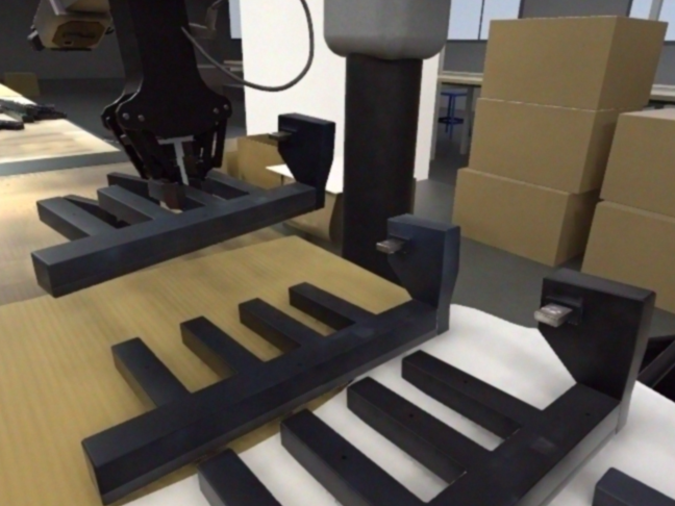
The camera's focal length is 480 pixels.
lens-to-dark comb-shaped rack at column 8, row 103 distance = 47 in.
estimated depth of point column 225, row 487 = 7 in.
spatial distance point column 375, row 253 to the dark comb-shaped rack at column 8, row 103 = 39 in.
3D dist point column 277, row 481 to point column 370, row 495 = 2 in.
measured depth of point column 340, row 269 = 16 in.
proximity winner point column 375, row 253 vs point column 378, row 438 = Point column 378, row 438.
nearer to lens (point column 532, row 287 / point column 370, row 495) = Point column 370, row 495.
